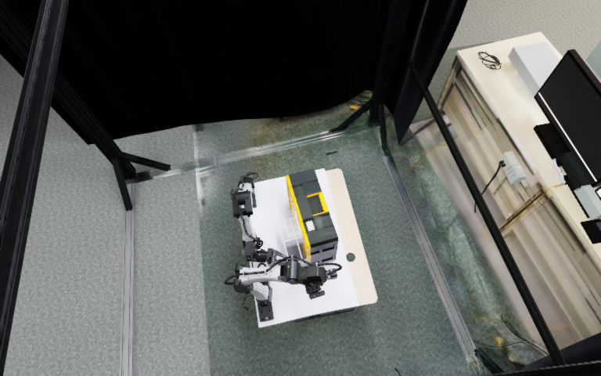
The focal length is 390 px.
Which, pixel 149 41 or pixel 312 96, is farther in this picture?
pixel 312 96

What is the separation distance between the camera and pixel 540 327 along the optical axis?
1.764m

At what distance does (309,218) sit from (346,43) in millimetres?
1475

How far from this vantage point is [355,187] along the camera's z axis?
287.2 centimetres

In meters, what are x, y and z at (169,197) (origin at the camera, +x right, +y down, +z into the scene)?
(-0.980, 0.067, 2.882)

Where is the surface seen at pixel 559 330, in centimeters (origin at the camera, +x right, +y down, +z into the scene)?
(158.5, 86.8, 235.5)

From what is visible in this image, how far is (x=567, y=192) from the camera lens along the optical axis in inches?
79.69

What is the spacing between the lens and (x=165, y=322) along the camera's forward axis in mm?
2450

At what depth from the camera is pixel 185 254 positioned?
2.660 m

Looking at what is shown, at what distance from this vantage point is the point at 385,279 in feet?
8.329

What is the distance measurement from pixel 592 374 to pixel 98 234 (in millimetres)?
2837

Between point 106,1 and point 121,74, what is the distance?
545 millimetres

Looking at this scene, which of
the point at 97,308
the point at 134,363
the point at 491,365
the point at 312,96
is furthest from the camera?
the point at 312,96

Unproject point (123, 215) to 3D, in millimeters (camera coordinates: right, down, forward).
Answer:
(-1297, 198, 2822)

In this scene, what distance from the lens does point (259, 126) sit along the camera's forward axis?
3172 millimetres

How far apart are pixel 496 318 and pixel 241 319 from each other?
1596 mm

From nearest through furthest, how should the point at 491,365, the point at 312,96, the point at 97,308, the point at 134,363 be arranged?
the point at 491,365
the point at 134,363
the point at 97,308
the point at 312,96

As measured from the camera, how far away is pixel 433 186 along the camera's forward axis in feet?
9.380

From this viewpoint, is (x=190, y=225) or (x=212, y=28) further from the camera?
(x=190, y=225)

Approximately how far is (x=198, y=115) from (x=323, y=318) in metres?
1.836

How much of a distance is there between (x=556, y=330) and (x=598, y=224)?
84.1cm

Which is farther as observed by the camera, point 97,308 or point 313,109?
point 313,109

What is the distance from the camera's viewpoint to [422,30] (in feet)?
7.735
